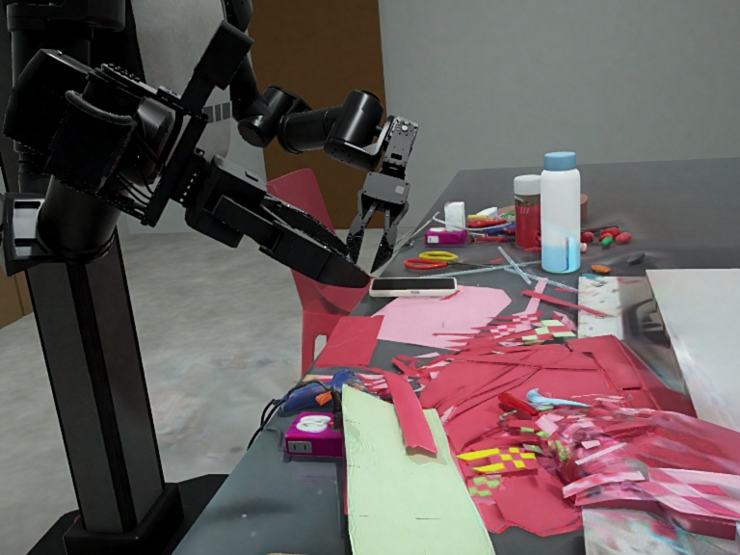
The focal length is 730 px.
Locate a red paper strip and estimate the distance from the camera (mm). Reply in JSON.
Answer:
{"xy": [410, 409], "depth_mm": 917}

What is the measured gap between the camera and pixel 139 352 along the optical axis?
132.5 cm

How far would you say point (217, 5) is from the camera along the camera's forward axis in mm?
1073

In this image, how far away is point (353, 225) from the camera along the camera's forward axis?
127.9cm

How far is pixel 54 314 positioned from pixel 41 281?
0.06 meters

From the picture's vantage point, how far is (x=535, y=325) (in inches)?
47.89

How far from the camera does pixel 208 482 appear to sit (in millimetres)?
1615

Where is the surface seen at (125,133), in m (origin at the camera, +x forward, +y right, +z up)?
(0.568, -0.190, 0.112)

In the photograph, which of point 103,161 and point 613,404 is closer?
point 103,161

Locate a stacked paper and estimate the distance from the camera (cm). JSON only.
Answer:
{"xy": [557, 359], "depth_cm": 104.3}

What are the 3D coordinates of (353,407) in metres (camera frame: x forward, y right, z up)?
(0.880, -0.020, -0.156)

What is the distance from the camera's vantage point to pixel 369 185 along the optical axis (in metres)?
1.29

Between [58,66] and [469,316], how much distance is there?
849mm

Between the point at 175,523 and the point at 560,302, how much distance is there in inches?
32.90

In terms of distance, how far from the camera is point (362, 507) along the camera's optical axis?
0.73 metres

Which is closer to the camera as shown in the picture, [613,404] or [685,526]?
[685,526]

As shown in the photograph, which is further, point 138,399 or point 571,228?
point 571,228

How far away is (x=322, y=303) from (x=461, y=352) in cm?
110.1

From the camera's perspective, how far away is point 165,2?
0.95m
